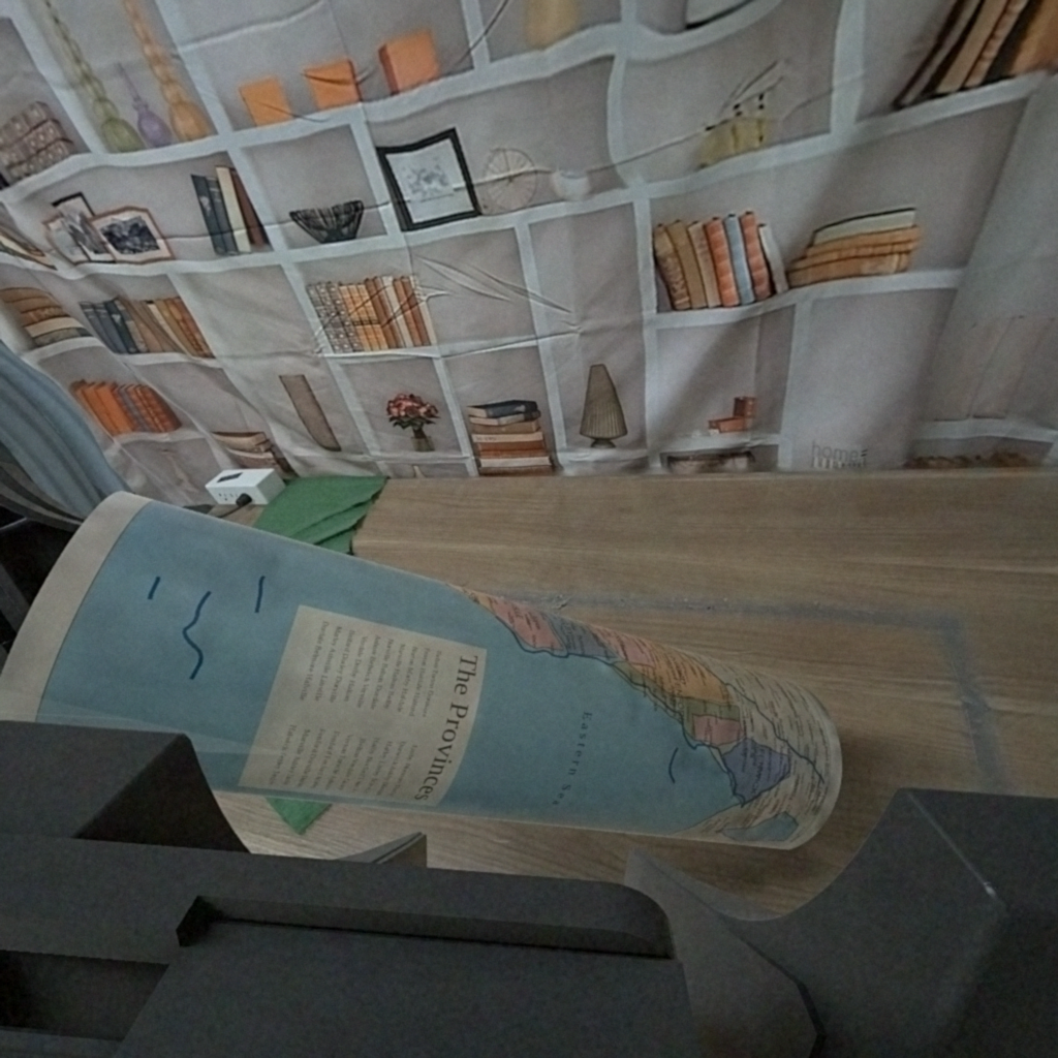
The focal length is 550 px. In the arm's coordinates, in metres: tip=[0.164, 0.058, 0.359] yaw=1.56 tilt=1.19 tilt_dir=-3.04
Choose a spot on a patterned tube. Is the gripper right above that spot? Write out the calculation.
Patterned tube: at (584, 732)
Where the gripper would land: (663, 1039)
Offset right in the image ≈ -0.005 m
Offset up in the image ≈ 0.093 m
Image right, in the arm's axes = (cos(yaw), sin(yaw)) = (cos(1.56), sin(1.56)) = (0.011, 1.000)
Image up, in the arm's axes = (-sin(yaw), cos(yaw)) = (-1.000, 0.011)
Move = offset right * image right + offset up * image up = -0.005 * (0.011, 1.000) + 0.093 * (-1.000, 0.011) = (-0.093, -0.004) m
New position = tip + move = (0.164, 0.058) + (-0.093, -0.004) = (0.071, 0.054) m
Distance to move = sqrt((-0.093)^2 + (-0.004)^2) = 0.093 m
Lined up (within 0.02 m)? 0.093 >= 0.02, so no
